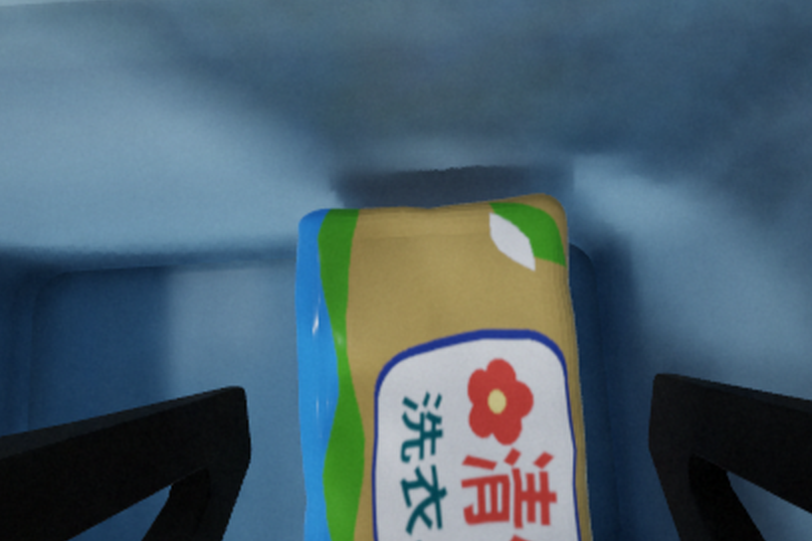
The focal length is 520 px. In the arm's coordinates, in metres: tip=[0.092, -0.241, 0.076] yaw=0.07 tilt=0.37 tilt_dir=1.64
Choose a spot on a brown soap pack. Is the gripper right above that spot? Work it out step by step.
Brown soap pack: pixel (397, 319)
Where the gripper would land: (449, 395)
Offset right in the picture ~ -0.011 m
Offset up in the picture ~ 0.017 m
Picture right, in the arm's axes = (cos(yaw), sin(yaw)) = (cos(0.07), sin(0.07)) = (0.998, 0.070)
Picture up, in the arm's axes = (-sin(yaw), cos(yaw)) = (-0.070, 0.998)
Move = offset right * picture right + offset up * picture up = -0.011 * (0.998, 0.070) + 0.017 * (-0.070, 0.998) = (-0.012, 0.016) m
New position = tip + move = (0.092, -0.241) + (-0.012, 0.016) = (0.080, -0.225) m
Distance to move = sqrt((-0.012)**2 + 0.016**2) = 0.02000 m
Lined up (within 0.02 m)? 0.02000 >= 0.02, so no
